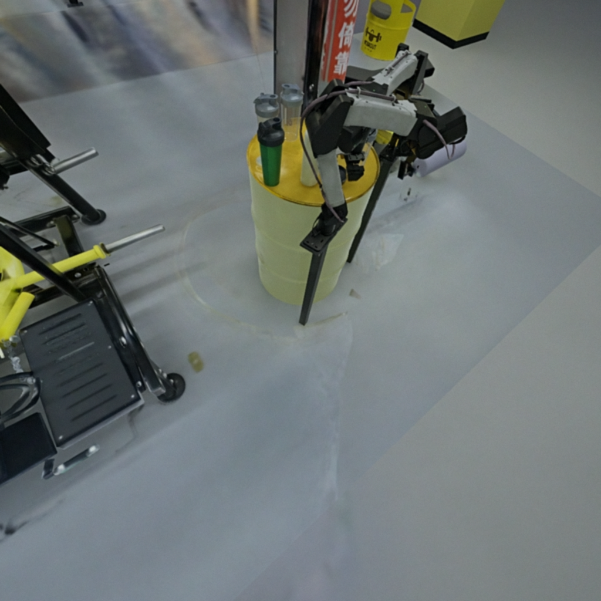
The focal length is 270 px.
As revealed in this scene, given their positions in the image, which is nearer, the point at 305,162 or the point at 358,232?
the point at 305,162

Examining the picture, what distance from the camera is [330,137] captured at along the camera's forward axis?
61.9cm

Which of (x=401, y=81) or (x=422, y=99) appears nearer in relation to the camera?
(x=422, y=99)

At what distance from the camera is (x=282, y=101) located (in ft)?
3.519

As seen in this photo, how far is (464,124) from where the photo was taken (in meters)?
0.668

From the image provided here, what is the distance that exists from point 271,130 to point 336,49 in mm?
561

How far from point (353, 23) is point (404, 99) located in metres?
0.438

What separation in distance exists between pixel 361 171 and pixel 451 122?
0.299 metres

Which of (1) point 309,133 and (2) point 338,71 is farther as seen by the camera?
(2) point 338,71

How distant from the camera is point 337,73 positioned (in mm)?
1176

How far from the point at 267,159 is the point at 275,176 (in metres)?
0.080

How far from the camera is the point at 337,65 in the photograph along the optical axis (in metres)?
1.149

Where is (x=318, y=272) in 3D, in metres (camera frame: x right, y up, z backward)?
(0.079, 0.126, -1.183)

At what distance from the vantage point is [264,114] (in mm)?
1020

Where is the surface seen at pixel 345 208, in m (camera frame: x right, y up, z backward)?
(0.142, 0.291, -0.847)

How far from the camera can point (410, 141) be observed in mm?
751

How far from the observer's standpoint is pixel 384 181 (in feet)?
4.472
